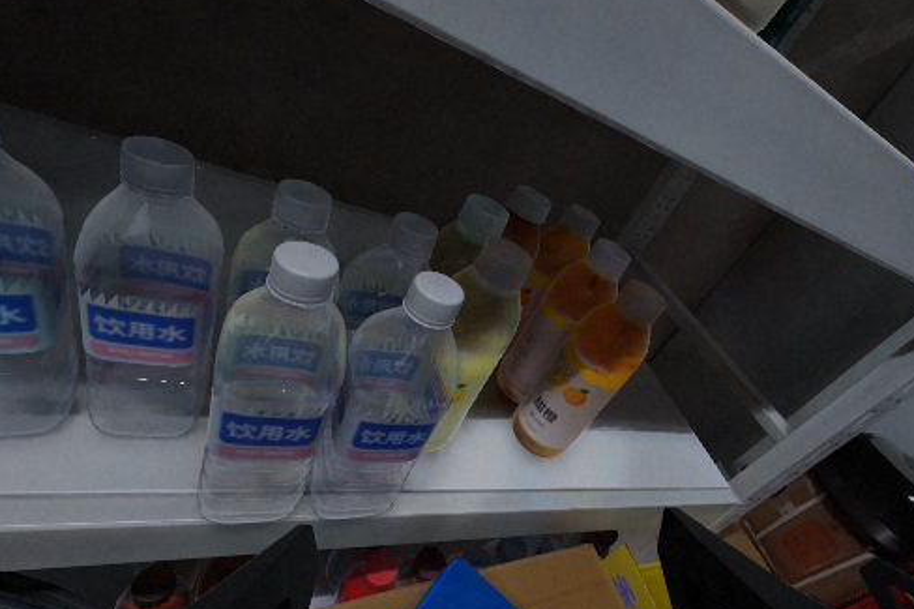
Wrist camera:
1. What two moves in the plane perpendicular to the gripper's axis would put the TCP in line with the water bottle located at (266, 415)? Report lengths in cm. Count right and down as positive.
[-11.5, 3.9]
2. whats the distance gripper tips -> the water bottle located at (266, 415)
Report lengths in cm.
16.9
